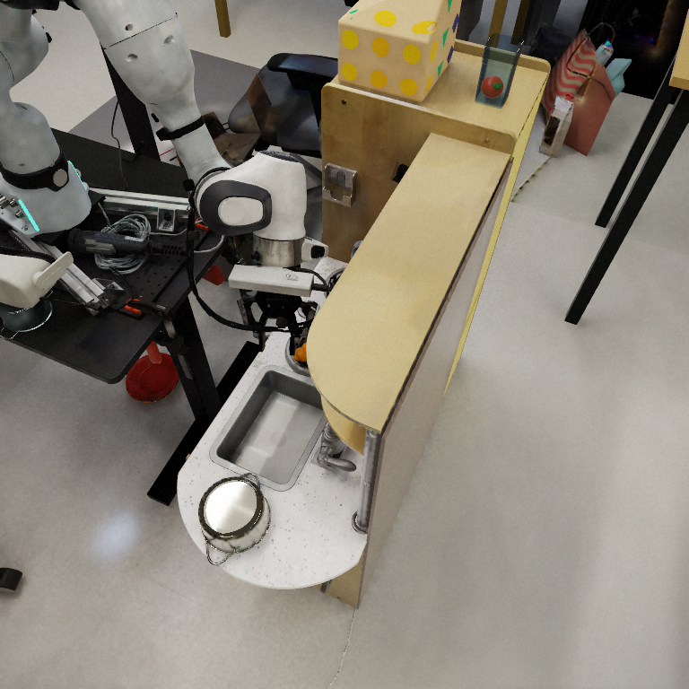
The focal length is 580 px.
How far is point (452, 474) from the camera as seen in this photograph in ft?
5.705

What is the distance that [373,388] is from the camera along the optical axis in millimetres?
750

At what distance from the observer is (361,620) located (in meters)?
1.496

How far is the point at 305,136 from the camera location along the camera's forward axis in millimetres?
1907

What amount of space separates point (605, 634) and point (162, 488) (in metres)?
1.245

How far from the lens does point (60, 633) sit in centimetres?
146.6

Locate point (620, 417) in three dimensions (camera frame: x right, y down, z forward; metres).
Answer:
(0.886, 0.235, 1.863)

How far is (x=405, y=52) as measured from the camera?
3.406 feet

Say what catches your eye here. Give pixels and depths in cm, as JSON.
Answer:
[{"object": "clear container", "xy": [505, 65], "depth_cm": 103.2}, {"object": "sink basin", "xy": [270, 427], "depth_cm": 126.0}, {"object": "white vr headset", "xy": [29, 282], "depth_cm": 104.6}, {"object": "black cylinder", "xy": [103, 241], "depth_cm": 121.1}, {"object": "grey cable", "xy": [126, 222], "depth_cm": 128.9}, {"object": "silver pot", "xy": [242, 504], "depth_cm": 102.4}]

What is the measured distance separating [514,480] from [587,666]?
1.633 feet

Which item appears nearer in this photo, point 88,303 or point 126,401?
point 88,303

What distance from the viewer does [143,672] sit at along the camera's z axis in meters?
1.419

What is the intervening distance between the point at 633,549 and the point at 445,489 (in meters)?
0.537

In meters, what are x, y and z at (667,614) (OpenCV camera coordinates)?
(0.844, 0.708, 1.517)

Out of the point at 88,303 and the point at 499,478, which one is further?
the point at 499,478

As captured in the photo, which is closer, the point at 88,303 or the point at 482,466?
the point at 88,303

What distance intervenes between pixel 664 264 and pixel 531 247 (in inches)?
20.23

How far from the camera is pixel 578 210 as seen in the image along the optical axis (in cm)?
245.2
